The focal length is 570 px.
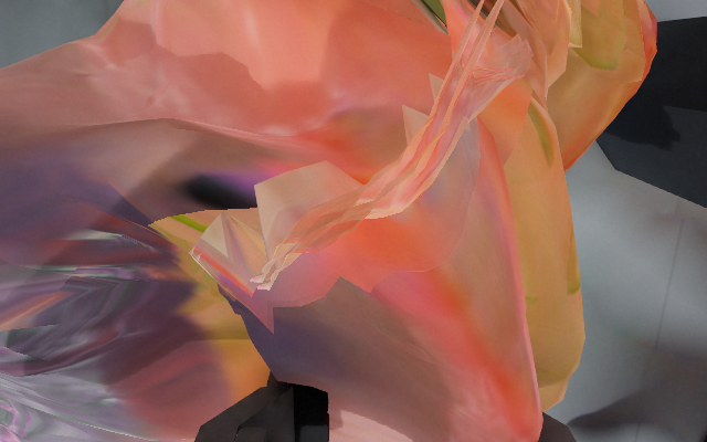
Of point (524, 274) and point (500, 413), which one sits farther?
point (524, 274)

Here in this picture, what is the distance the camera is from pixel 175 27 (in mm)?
147

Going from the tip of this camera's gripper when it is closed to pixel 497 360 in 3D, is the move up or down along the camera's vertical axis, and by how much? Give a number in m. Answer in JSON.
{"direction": "up", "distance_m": 0.018}

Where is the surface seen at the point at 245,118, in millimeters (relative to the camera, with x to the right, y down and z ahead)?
(-23, -22, 124)

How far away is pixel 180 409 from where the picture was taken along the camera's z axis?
0.158 m

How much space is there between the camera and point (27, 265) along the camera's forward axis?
0.117 meters

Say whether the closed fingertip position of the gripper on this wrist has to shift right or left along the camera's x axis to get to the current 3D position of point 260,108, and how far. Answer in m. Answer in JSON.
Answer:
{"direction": "left", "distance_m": 0.026}

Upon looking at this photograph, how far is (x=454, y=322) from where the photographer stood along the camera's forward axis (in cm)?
9.3

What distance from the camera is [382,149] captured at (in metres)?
0.112

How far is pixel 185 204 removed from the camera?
0.399ft

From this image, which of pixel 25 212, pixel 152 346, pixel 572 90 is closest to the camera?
pixel 25 212

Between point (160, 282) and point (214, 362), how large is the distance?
3.4cm

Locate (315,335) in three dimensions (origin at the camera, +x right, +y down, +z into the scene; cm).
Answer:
(-0.8, 2.3, 11.4)

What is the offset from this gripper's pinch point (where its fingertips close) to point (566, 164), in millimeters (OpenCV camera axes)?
(101, -71, 133)

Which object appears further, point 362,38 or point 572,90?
point 572,90

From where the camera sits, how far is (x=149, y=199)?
12.2 centimetres

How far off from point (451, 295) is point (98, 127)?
79 millimetres

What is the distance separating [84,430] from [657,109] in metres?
0.549

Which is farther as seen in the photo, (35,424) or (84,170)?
(35,424)

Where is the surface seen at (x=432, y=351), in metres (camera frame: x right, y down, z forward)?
(0.013, 0.022, 0.095)

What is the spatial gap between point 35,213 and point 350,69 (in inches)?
2.77

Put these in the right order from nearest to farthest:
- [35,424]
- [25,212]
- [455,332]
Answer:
[455,332] < [25,212] < [35,424]

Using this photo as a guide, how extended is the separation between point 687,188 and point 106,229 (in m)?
0.637

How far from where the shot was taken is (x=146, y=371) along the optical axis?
0.490ft

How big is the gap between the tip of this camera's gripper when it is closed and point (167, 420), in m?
0.059

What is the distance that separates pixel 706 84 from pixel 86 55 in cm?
51.7

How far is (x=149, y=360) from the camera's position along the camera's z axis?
5.84 inches
